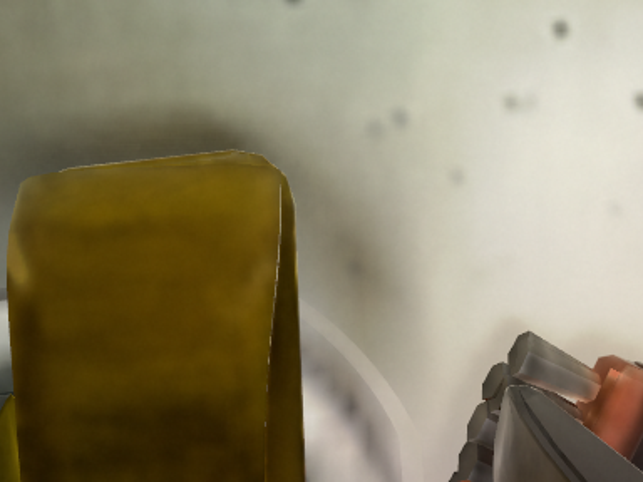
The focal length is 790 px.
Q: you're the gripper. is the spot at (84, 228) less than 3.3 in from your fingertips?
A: Yes.
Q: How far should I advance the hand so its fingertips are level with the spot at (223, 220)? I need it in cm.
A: ~0.7 cm.
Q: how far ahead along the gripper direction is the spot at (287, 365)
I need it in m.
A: ~0.007 m.
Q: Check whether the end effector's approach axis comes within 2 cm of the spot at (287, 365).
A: Yes.
